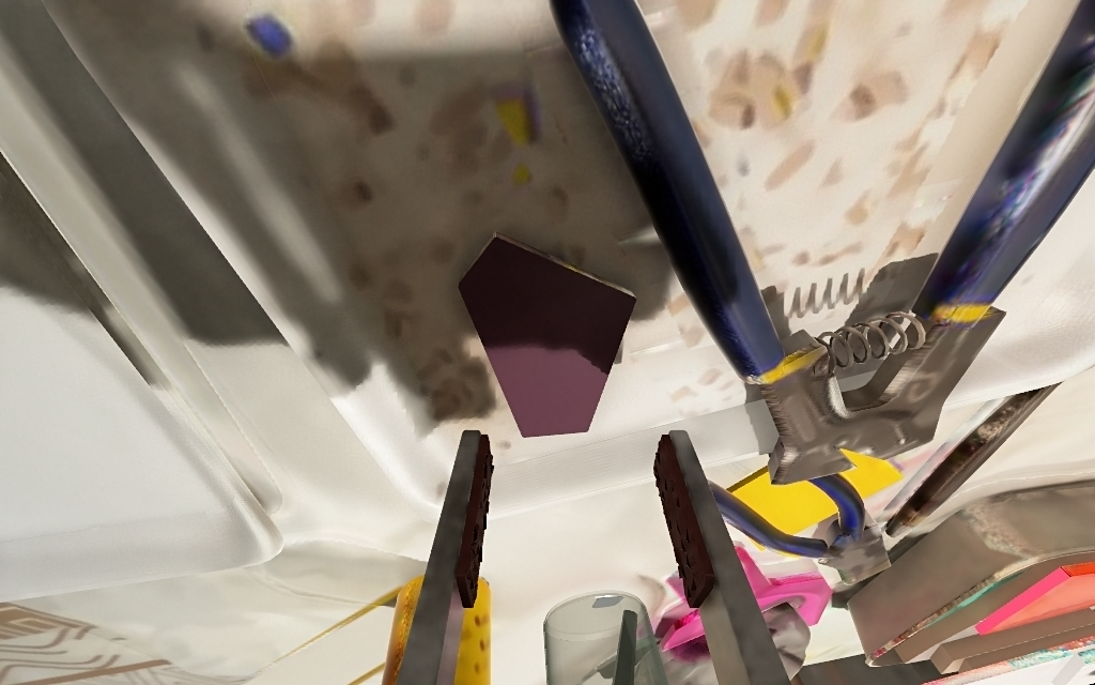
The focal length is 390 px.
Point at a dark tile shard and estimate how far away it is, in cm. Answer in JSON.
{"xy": [520, 309], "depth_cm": 12.5}
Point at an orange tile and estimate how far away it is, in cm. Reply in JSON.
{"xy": [1046, 596], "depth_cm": 22.2}
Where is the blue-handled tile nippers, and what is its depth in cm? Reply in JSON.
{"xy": [981, 268], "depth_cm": 11.2}
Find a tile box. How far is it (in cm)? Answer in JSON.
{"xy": [1024, 523], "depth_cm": 22.8}
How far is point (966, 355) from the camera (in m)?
0.13
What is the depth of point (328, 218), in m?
0.11
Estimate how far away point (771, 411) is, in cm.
13.7
